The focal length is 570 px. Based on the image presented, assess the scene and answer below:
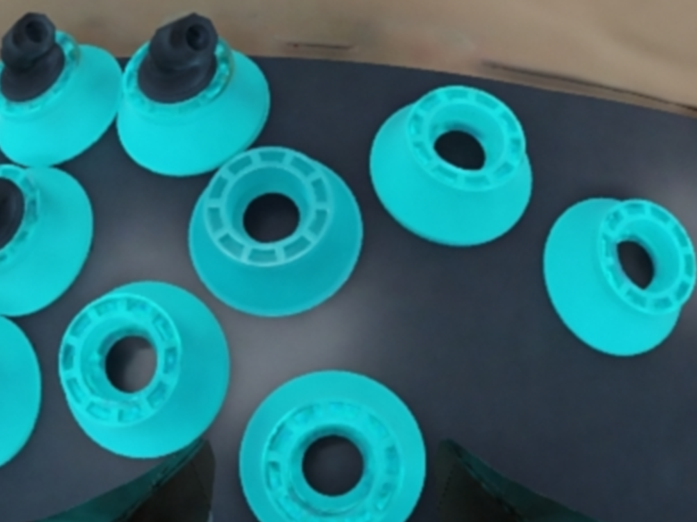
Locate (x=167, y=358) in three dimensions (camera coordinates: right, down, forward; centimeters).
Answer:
(-5.6, 2.9, 16.7)

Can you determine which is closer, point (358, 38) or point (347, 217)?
point (347, 217)

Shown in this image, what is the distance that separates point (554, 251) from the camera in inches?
7.96

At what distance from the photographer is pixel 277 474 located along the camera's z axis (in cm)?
16.0

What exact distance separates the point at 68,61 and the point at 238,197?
0.09 m

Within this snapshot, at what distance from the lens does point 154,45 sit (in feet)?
0.57

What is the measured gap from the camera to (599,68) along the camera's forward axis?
0.755 ft

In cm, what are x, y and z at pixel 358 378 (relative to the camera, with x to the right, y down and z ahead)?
(0.3, 3.9, 18.8)

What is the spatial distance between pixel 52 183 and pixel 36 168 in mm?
20

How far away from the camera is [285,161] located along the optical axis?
18.5 cm

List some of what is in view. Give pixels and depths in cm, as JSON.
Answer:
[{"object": "turquoise flared ring", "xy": [172, 420], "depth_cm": 17.2}]

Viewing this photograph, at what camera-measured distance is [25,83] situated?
0.619 feet

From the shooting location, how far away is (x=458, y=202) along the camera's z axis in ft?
0.63

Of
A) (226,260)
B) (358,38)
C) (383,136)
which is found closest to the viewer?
(226,260)

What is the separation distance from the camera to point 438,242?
8.05 inches

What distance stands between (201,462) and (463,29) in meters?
0.19

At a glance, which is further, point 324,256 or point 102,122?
point 102,122

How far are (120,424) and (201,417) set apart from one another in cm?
3.0
